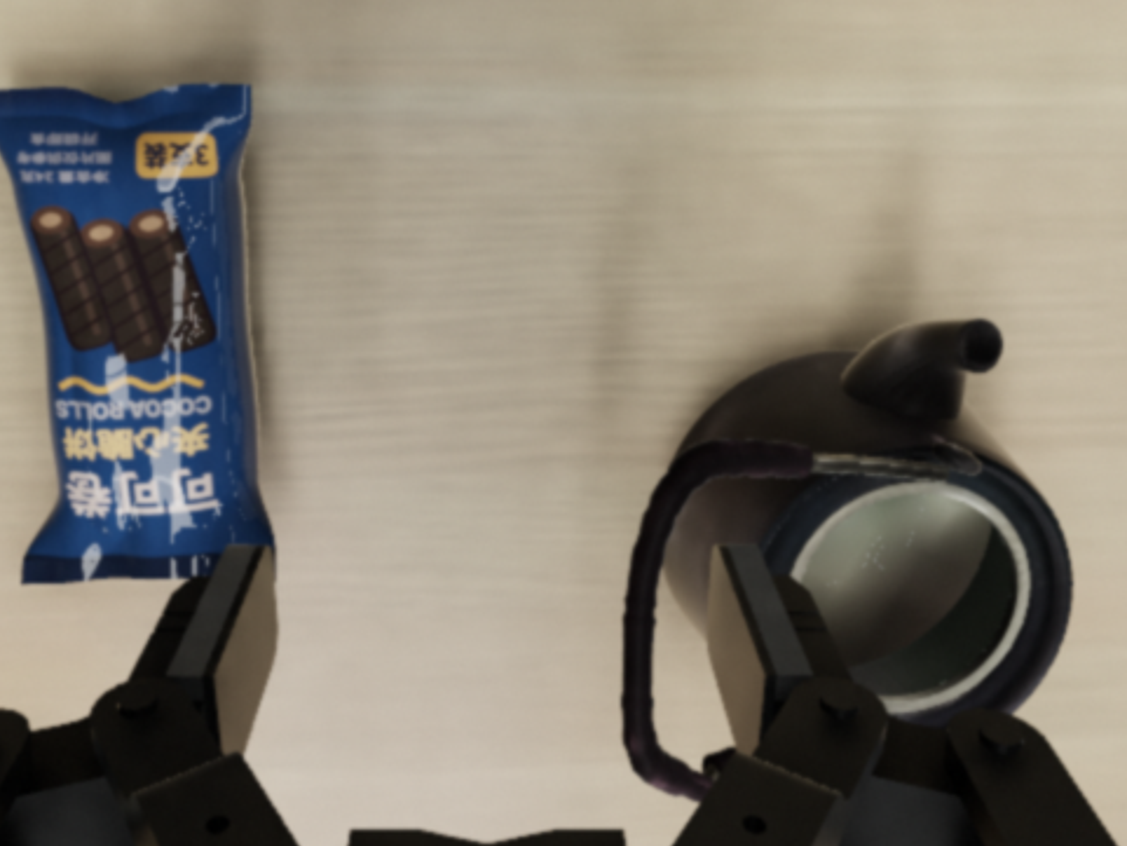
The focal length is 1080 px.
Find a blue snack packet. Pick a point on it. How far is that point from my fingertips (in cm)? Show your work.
Where the fingertips would meet: pixel (492, 584), depth ≈ 18.8 cm
Blue snack packet: pixel (179, 444), depth ≈ 25.3 cm
Forward = object depth - fingertip depth = 25.3 - 18.8 = 6.5 cm
Right of the fingertips ≈ -7.4 cm
Down from the fingertips ≈ -1.7 cm
Total distance = √(forward² + right² + down²) = √(6.5² + (-7.4)² + (-1.7)²) = 10.0 cm
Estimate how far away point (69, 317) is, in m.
0.248
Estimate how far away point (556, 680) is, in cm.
30.7
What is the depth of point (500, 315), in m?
0.282
